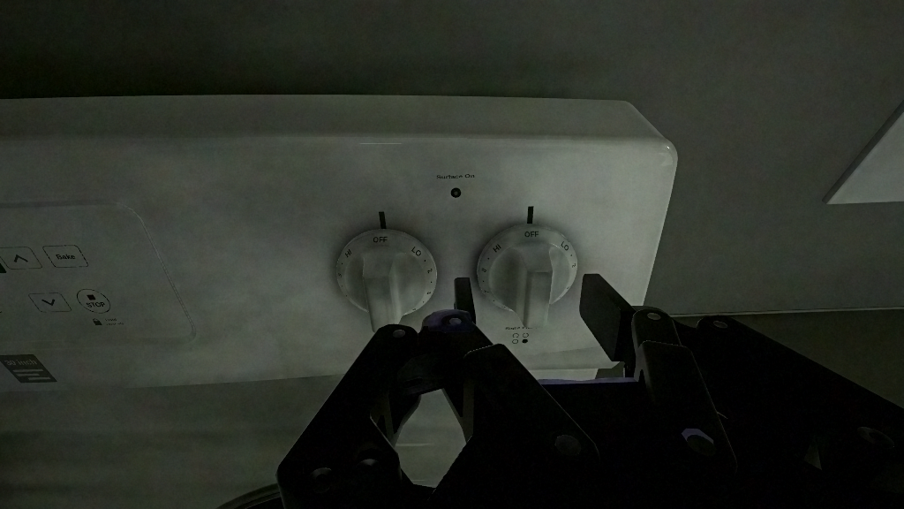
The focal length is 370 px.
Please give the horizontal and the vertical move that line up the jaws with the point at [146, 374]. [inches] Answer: The end effector points straight at the point at [146, 374] after shifting 9.0 in to the left and 3.1 in down.
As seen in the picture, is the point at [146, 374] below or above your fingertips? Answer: In the picture, the point at [146, 374] is below the fingertips.
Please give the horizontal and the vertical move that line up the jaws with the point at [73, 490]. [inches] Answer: The end effector points straight at the point at [73, 490] after shifting 14.2 in to the left and 8.9 in down.
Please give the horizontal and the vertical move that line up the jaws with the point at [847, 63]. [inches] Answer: The end effector points straight at the point at [847, 63] after shifting 8.6 in to the right and 4.2 in up.
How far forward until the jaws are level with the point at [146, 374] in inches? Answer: Moving straight along its axis, the tool tip reaches the level of the point at [146, 374] after 1.6 in.
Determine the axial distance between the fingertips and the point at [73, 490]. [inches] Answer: The forward offset of the point at [73, 490] from the gripper's fingertips along the gripper's pointing direction is 3.0 in.
